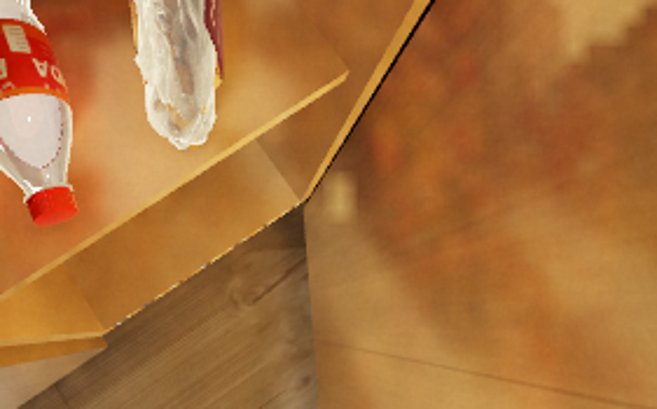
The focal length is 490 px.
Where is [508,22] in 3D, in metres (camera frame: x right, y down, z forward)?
(0.069, -0.074, 0.231)

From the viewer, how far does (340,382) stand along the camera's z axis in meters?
0.564

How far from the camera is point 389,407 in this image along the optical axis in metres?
0.395

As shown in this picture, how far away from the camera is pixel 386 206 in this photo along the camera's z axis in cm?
38.7

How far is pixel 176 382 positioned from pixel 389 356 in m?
0.510

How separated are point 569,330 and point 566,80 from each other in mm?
89

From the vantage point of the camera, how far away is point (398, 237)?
0.364 m

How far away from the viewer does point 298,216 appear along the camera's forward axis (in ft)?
2.867

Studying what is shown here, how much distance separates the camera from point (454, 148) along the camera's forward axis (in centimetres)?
27.9

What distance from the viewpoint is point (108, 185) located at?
1.159 ft

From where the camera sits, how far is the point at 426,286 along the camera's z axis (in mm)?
318

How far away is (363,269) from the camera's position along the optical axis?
45.4cm

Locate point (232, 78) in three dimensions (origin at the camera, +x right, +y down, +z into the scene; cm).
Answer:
(-8.4, -9.9, 39.5)

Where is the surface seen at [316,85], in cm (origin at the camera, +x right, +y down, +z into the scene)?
(-1.7, -9.3, 40.8)
